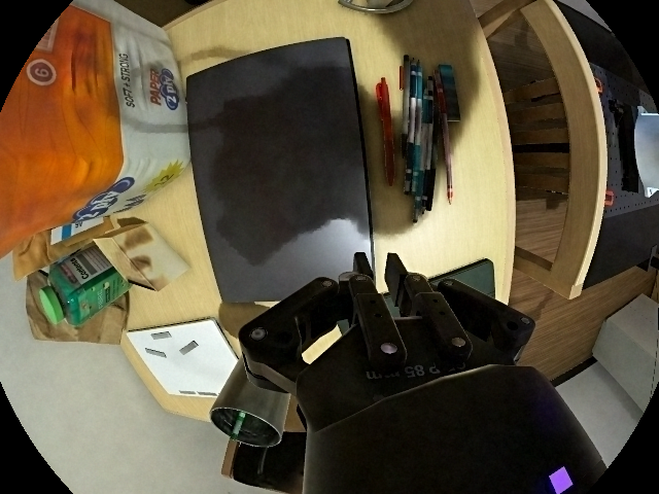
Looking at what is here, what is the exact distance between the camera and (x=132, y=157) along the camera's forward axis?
184 millimetres

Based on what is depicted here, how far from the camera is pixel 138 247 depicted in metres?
0.28

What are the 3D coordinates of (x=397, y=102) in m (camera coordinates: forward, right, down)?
(0.265, 0.087, -0.183)

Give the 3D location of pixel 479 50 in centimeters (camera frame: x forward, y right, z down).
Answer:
(22.6, 21.6, -28.3)

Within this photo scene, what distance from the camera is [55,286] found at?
7.69 inches

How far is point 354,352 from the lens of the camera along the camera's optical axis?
79mm

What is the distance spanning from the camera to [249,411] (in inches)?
7.21

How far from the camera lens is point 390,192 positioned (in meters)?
0.30

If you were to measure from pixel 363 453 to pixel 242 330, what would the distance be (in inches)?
2.44

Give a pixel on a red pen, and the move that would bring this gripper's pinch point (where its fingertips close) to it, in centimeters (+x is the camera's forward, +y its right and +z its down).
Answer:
[385, 108], offset (8.8, 3.6, -18.1)

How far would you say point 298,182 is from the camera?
0.29m

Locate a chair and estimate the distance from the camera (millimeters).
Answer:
(571, 246), 232 millimeters

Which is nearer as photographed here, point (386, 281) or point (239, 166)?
point (386, 281)

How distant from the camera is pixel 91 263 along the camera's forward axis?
27.1cm

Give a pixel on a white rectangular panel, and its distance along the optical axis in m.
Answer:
(207, 358), 0.397 m

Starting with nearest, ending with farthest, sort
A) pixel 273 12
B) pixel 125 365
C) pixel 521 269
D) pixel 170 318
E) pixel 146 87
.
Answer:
1. pixel 146 87
2. pixel 273 12
3. pixel 521 269
4. pixel 170 318
5. pixel 125 365

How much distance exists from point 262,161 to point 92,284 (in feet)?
1.09

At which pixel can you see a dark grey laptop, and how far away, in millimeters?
[289, 127], 266 millimeters

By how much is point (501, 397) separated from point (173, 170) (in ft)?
1.19

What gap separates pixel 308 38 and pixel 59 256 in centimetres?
49.6

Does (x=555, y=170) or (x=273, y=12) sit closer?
(x=273, y=12)
